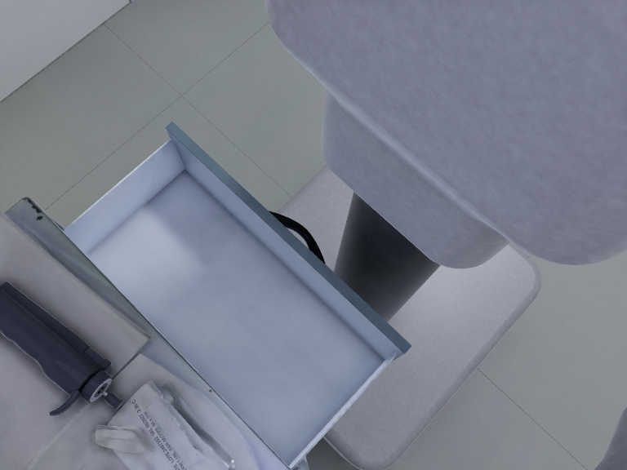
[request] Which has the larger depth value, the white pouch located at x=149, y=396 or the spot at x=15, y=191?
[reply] I think the spot at x=15, y=191.
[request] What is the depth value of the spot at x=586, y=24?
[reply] I'd estimate 0.182 m.
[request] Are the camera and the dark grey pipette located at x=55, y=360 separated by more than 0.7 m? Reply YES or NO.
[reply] NO.
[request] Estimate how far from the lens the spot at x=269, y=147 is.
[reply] 1.473 m or so.
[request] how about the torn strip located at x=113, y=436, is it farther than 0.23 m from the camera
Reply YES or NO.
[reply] YES.
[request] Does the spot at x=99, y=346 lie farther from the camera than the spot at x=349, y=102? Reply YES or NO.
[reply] YES.
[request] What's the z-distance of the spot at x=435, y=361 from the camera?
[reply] Estimated at 1.074 m.
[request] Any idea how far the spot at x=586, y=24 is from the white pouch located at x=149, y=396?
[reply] roughly 0.466 m
